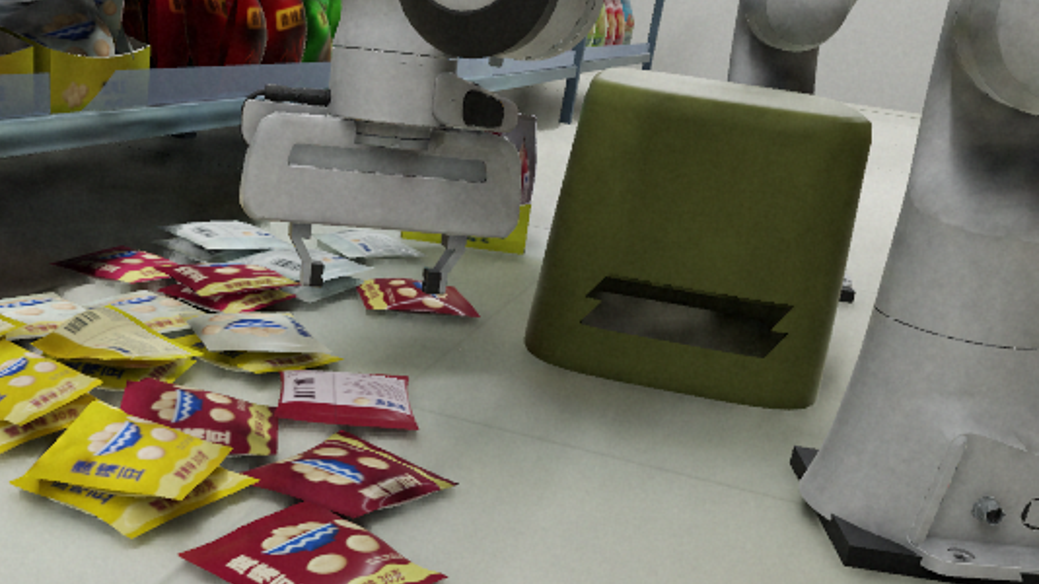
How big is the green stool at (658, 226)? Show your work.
Actual span ≈ 25.7 cm
Endpoints: (556, 206), (846, 264)
Apparent span = √((846 − 556)² + (264 − 206)²) = 296 px
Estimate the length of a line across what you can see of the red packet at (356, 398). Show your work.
Actual span ≈ 9.8 cm
Endpoints: (280, 393), (408, 402)
Apparent span = √((408 − 280)² + (402 − 393)²) = 128 px
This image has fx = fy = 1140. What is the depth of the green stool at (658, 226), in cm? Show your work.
Distance from the camera = focal length × actual span ÷ apparent span = 1140 × 25.7 ÷ 296 = 99.0 cm
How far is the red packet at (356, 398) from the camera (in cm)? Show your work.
Distance from the camera = focal length × actual span ÷ apparent span = 1140 × 9.8 ÷ 128 = 87.3 cm
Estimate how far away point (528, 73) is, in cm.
247.9
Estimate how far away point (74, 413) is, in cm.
77.8
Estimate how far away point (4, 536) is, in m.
0.636
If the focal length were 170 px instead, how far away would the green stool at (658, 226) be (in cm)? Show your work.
Distance from the camera = focal length × actual span ÷ apparent span = 170 × 25.7 ÷ 296 = 14.8 cm
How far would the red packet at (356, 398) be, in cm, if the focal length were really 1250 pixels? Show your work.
Distance from the camera = focal length × actual span ÷ apparent span = 1250 × 9.8 ÷ 128 = 95.7 cm
